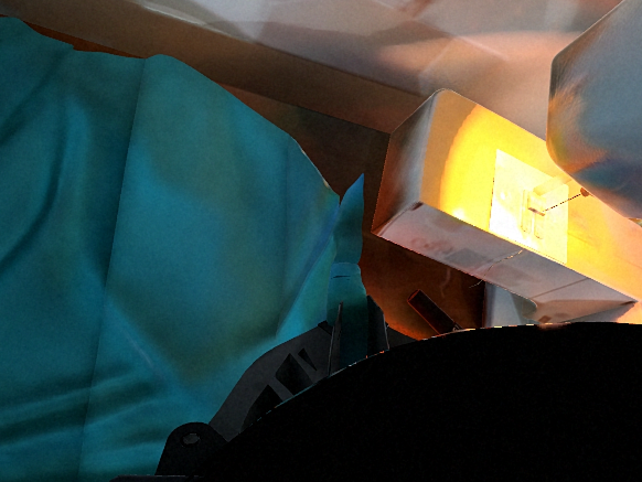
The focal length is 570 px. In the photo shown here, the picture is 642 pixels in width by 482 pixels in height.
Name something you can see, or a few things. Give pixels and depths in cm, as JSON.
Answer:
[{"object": "black cylinder", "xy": [436, 320], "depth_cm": 39.4}]

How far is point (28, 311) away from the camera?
0.29 meters

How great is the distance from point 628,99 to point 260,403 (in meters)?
0.20

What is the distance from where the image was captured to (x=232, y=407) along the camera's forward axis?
4.05 inches

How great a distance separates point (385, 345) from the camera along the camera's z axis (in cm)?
12.2

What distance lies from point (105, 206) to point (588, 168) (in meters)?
0.25

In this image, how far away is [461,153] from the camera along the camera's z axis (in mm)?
340

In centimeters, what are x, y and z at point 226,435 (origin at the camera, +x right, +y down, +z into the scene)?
(-1.6, 3.3, 9.7)

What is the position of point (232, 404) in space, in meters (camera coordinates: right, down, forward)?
(-0.016, 0.029, 0.104)

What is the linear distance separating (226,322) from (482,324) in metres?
0.22

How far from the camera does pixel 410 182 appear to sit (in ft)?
1.08

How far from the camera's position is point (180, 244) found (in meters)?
0.30

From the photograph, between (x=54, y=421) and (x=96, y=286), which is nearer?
(x=54, y=421)

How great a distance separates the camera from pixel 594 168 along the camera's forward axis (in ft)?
0.82

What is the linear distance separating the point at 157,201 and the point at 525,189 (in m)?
0.22

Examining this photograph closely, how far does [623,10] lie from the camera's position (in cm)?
25.3
